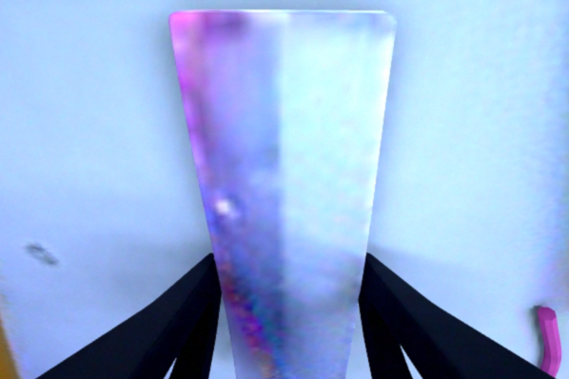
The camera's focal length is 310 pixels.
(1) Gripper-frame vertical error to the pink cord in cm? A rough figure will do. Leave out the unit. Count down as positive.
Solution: +5
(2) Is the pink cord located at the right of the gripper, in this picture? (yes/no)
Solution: yes
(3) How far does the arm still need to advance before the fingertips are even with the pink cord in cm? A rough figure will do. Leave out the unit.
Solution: 1
